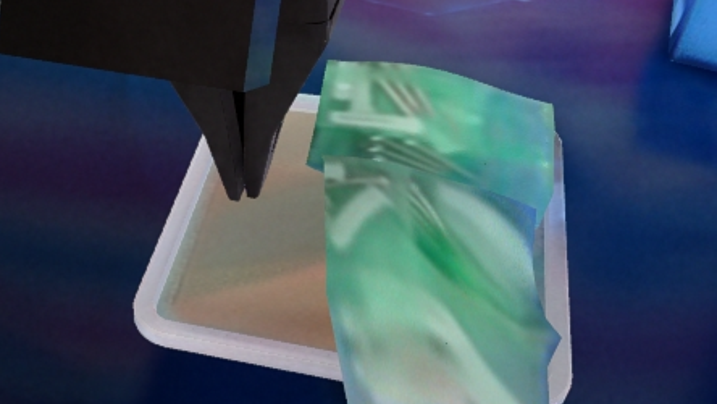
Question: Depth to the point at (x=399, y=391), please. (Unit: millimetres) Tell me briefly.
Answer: Depth: 247 millimeters.

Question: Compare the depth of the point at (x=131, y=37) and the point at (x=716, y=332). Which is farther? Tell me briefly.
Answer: The point at (x=716, y=332), I'd say.

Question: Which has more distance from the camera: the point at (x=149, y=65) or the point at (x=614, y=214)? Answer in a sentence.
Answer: The point at (x=614, y=214) is farther.

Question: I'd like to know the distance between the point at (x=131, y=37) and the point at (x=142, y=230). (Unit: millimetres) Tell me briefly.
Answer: Looks like 169 millimeters.

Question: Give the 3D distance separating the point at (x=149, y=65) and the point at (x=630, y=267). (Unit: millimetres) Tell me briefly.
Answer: Best guess: 218 millimeters.

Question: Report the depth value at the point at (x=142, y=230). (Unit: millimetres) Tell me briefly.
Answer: Maybe 301 millimeters.

